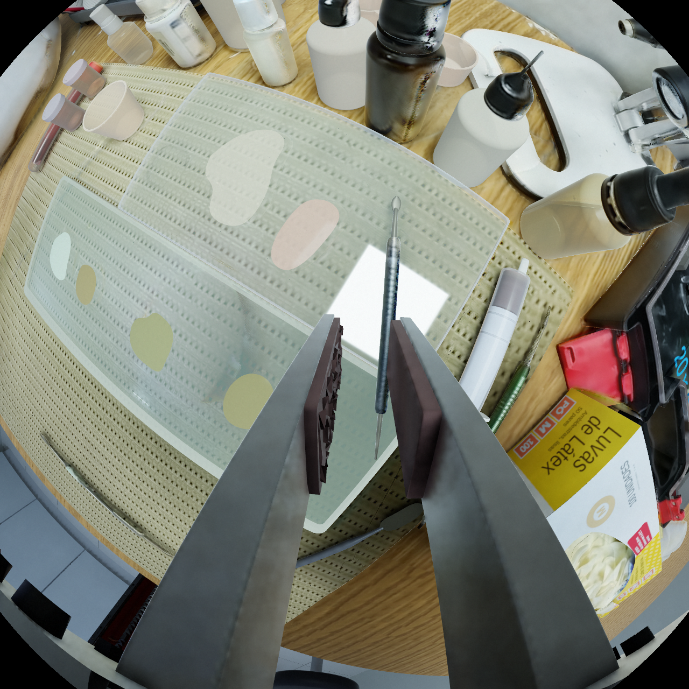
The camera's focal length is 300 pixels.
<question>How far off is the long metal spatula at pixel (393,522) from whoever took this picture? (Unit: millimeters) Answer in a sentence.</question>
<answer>Seen from the camera, the long metal spatula at pixel (393,522) lies at a depth of 145 millimeters.</answer>
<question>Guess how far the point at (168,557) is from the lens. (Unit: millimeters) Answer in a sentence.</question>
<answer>From the viewpoint of this photo, the point at (168,557) is 166 millimeters away.</answer>
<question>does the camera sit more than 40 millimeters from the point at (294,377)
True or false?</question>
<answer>True</answer>
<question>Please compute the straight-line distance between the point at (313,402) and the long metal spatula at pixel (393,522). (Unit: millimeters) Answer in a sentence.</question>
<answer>The segment joining the point at (313,402) and the long metal spatula at pixel (393,522) has a length of 138 millimeters.</answer>
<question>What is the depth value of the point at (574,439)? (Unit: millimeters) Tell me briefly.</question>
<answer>The point at (574,439) is at a depth of 114 millimeters.</answer>
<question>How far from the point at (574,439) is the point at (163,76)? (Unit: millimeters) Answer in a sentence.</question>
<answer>A string stretched from the point at (163,76) to the point at (574,439) would measure 328 millimeters.</answer>
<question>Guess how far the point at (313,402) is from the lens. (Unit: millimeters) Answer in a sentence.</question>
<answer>The point at (313,402) has a depth from the camera of 45 millimeters.</answer>
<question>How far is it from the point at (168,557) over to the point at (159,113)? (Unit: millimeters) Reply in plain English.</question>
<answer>Straight-line distance, the point at (168,557) to the point at (159,113): 316 millimeters.</answer>
